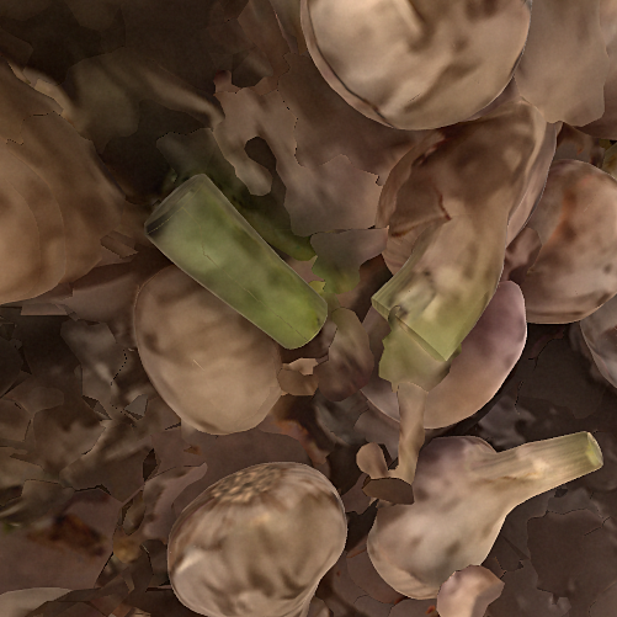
Compare the trimmed garlic bulb at pixel (466,494) with the spot at pixel (116,189): which one is closer to the camera?
[A] the trimmed garlic bulb at pixel (466,494)
[B] the spot at pixel (116,189)
B
Does the spot at pixel (187,64) appear deeper in the image than the spot at pixel (453,610)?
[A] No
[B] Yes
A
Check: the spot at pixel (150,589) nearer than 100 millimetres to camera?
[A] No
[B] Yes
A
Tell me the distance from the viewpoint to the spot at pixel (232,527).
[A] 147 millimetres
[B] 283 millimetres
A
